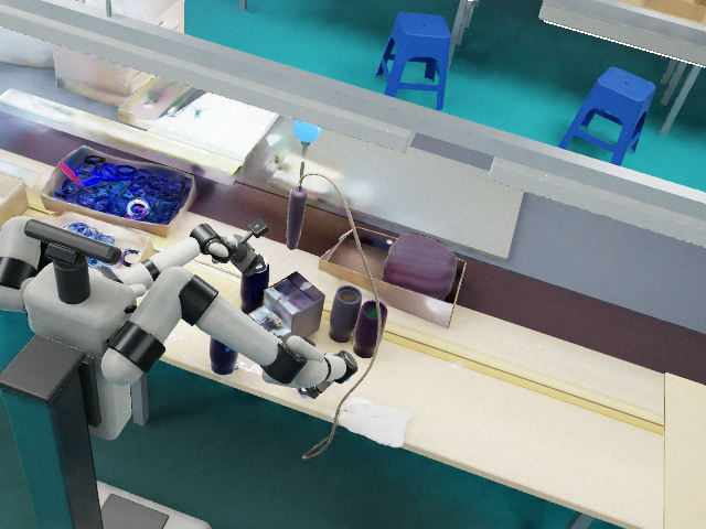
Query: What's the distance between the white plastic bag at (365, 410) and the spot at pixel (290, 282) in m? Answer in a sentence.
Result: The Euclidean distance from the white plastic bag at (365, 410) to the spot at pixel (290, 282) measures 0.42 m.
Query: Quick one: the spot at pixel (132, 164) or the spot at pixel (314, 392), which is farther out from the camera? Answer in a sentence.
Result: Of the spot at pixel (314, 392) and the spot at pixel (132, 164), the one farther from the camera is the spot at pixel (132, 164).
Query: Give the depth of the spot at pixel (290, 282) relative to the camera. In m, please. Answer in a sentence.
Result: The distance from the camera to the spot at pixel (290, 282) comes out to 2.17 m.
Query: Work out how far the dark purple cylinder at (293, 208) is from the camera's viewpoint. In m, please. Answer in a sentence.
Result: The z-distance from the camera to the dark purple cylinder at (293, 208) is 1.87 m.
